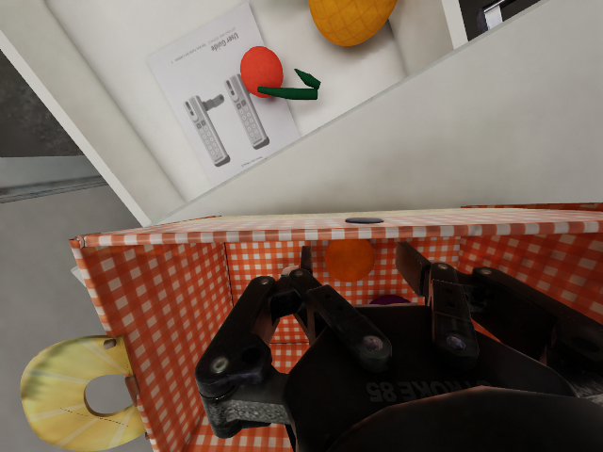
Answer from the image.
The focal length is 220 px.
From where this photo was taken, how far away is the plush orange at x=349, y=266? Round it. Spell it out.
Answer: Seventeen centimetres
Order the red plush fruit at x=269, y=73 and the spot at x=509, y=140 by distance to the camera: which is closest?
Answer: The spot at x=509, y=140
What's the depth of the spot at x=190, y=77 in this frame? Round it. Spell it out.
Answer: Twenty-nine centimetres
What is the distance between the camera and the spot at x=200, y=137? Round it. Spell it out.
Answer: Thirty-two centimetres
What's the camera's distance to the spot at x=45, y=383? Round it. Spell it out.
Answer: Ten centimetres
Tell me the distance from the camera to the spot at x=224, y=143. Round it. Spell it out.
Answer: Thirty-two centimetres
